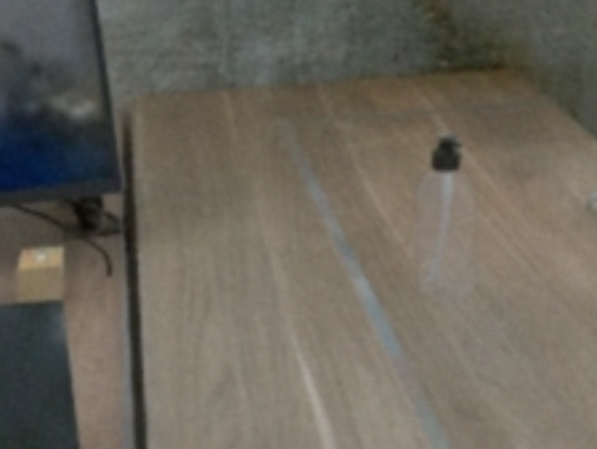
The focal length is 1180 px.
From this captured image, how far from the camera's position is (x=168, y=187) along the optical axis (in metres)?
1.747

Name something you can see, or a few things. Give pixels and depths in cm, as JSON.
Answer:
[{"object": "dispenser bottle", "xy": [455, 229], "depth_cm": 134.2}]

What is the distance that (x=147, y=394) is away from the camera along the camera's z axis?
1206 mm

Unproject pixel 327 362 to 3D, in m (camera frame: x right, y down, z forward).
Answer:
(0.030, 0.147, 1.256)

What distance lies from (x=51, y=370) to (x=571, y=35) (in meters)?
1.491

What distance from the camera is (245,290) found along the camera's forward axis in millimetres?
1421

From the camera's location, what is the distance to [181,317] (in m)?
1.361

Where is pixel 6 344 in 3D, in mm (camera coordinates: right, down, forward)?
(-266, 109, 1065)

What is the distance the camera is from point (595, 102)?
2.322m

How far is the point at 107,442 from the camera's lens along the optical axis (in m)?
1.195

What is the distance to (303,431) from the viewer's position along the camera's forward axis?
113.5 cm

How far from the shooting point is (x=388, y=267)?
1.471 metres
